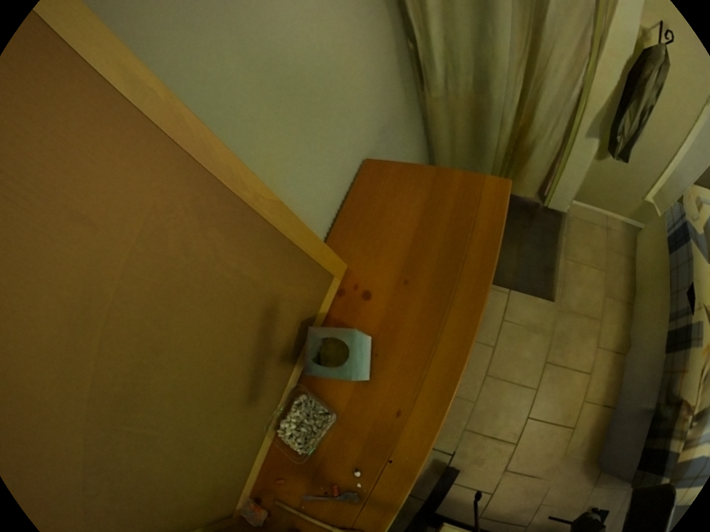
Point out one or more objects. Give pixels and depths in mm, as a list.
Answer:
- tissue box [335,343]: 674 mm

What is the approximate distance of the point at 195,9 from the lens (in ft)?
0.93

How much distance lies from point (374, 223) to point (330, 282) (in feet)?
0.75

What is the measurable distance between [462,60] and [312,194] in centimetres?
93.3

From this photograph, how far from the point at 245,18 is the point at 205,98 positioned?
0.634 feet

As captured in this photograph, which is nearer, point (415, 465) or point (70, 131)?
point (70, 131)

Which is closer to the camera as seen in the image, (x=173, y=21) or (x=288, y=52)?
(x=173, y=21)

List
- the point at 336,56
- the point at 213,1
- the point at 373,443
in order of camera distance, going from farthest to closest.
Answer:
1. the point at 336,56
2. the point at 373,443
3. the point at 213,1

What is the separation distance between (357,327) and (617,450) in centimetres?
152.0

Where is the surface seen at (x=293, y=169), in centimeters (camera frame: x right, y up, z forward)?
(-15.1, 23.7, 66.3)

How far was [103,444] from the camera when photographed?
0.26 meters

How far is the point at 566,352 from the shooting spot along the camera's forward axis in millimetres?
1195

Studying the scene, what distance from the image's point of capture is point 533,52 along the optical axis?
749mm

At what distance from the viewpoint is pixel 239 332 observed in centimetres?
50.2

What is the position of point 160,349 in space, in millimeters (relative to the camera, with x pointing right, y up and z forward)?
(-302, -130, 357)

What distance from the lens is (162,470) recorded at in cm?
36.4

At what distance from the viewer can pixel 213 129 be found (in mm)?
428

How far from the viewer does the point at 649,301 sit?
0.95 meters
